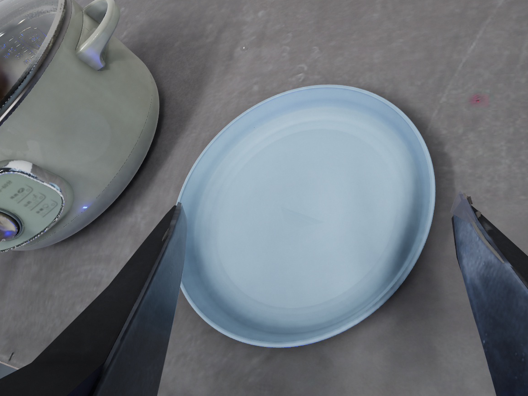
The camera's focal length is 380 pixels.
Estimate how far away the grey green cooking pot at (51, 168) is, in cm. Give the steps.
Actual size ≈ 21.5 cm
Edge pixels: (6, 251), (122, 43)
Size in pixels = √((122 - 6)² + (251 - 43)²) = 238 px
Depth = focal length × actual size / size in pixels = 380 × 21.5 / 238 = 34.3 cm
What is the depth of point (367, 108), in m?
0.29
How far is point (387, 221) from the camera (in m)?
0.25
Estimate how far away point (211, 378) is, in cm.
25.7
